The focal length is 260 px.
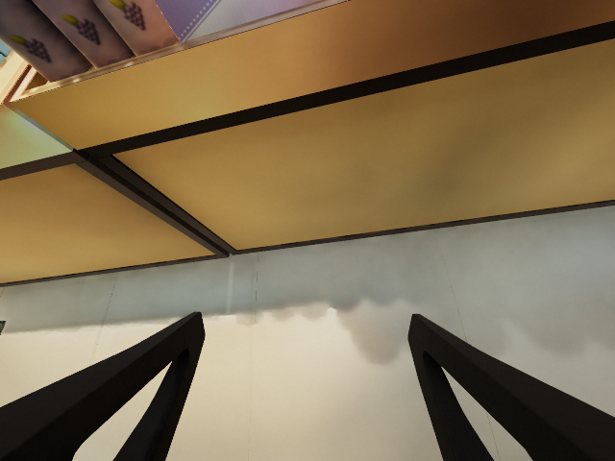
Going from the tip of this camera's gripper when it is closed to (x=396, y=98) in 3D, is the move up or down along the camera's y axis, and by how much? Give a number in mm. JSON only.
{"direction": "up", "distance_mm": 248}

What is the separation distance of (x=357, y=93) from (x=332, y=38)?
0.091 m

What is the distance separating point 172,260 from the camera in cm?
98.3

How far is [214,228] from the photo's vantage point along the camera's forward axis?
78.3 centimetres

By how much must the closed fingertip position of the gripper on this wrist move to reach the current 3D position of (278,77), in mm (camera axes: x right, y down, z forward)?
(-40, -252, 250)

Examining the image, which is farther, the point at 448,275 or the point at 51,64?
the point at 448,275

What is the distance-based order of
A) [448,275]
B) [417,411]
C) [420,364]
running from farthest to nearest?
1. [448,275]
2. [417,411]
3. [420,364]

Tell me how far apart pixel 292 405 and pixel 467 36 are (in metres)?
0.853

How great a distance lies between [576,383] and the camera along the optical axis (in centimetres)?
61.0

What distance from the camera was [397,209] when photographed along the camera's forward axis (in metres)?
0.731

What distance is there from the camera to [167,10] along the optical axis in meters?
0.306

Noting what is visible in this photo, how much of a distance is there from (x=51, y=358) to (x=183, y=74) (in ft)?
3.888

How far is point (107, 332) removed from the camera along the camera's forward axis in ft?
3.128

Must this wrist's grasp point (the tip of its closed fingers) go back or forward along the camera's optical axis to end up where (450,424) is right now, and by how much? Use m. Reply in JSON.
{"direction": "back", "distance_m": 0.028}

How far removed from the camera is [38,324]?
3.416 ft

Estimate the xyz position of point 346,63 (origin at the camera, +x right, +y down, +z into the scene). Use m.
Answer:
(0.052, -0.222, 0.352)

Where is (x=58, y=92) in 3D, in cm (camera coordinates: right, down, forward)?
(-35.0, -19.3, 37.1)

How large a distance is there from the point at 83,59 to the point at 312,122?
13.89 inches

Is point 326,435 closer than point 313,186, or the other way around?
point 313,186

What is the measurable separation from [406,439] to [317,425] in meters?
0.219

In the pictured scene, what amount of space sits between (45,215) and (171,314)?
0.459 metres

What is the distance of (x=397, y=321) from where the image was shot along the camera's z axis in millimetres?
751

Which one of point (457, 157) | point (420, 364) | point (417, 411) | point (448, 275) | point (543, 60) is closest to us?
point (420, 364)

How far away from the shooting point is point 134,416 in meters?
0.807

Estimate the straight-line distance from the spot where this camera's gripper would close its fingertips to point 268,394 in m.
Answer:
0.769

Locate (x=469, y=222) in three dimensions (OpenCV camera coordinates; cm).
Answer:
(49.3, -2.5, 80.6)
